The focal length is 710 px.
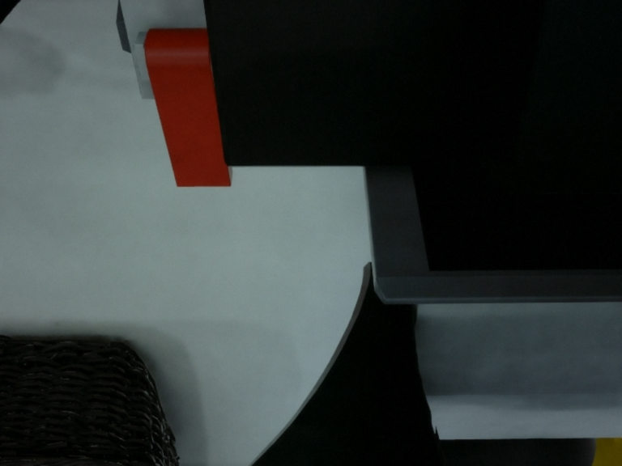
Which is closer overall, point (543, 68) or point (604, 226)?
point (543, 68)

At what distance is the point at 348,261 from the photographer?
40.1 cm

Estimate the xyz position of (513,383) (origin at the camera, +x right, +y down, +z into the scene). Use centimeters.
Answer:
(3.0, 2.2, 10.5)

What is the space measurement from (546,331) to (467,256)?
15mm

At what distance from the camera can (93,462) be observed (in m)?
0.366

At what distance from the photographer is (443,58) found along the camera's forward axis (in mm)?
92

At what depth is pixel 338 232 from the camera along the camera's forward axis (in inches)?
15.15

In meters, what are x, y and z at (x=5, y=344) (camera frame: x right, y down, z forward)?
(-0.191, 0.069, 0.443)

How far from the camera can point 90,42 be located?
0.304 metres

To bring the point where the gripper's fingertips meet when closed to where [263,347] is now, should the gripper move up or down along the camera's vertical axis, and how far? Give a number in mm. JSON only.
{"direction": "down", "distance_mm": 62}

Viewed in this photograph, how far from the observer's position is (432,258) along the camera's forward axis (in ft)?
0.306

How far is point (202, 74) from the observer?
6.95 inches

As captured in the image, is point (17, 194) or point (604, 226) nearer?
point (604, 226)

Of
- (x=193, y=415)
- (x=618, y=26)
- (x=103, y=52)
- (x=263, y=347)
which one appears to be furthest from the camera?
(x=193, y=415)

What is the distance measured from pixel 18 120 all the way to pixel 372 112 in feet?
0.916

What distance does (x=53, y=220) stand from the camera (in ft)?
1.243

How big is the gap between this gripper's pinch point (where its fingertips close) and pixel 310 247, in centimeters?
27.7

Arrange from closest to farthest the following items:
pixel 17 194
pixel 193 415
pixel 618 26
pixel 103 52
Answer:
pixel 618 26, pixel 103 52, pixel 17 194, pixel 193 415

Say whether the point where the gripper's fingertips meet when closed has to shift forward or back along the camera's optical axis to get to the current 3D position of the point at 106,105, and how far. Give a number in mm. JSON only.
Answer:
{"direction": "forward", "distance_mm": 208}

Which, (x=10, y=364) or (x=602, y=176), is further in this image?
(x=10, y=364)

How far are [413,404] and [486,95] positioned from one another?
4.0 centimetres

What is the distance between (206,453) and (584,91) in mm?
526

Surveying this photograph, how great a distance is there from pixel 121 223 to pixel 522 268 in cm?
31.6

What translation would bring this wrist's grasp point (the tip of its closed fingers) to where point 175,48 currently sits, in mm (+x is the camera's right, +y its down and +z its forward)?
(-76, -57, 54)

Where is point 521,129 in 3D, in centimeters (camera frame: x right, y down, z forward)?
(2.4, -1.2, 8.3)

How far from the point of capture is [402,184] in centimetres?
10.4

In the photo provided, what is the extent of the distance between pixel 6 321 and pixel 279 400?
0.617 ft
